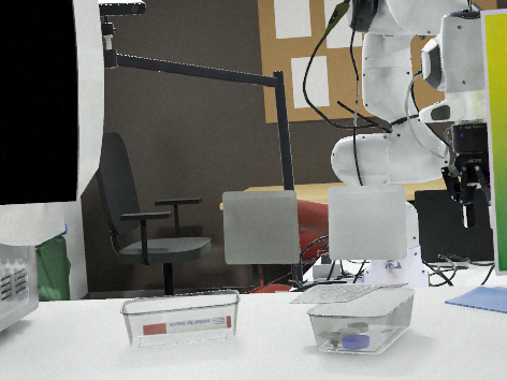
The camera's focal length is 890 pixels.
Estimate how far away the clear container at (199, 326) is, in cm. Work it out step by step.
Physical size ≈ 16.2 cm
Edges: (125, 325), (237, 313)
Size in pixels = √((237 - 125)² + (325 - 313)²) = 113 px
Distance from the camera = focal length × physical size / size in pixels = 890 × 16.2 / 113 = 127.6 cm
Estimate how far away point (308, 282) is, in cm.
228.0
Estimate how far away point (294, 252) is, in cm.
101.6
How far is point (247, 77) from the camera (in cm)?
217.8
